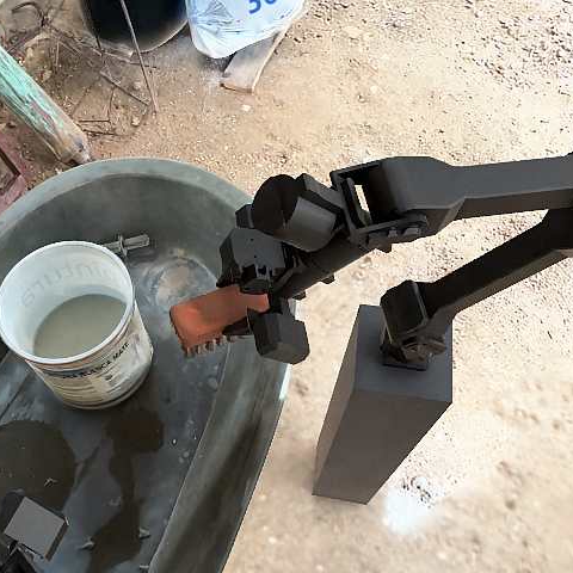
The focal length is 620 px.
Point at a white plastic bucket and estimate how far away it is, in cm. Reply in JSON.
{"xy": [67, 332], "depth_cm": 90.0}
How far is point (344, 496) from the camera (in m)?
1.536
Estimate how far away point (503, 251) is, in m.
0.713
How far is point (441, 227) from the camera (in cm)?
57.7
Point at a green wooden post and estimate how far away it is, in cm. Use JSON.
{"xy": [13, 84], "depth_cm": 205.9}
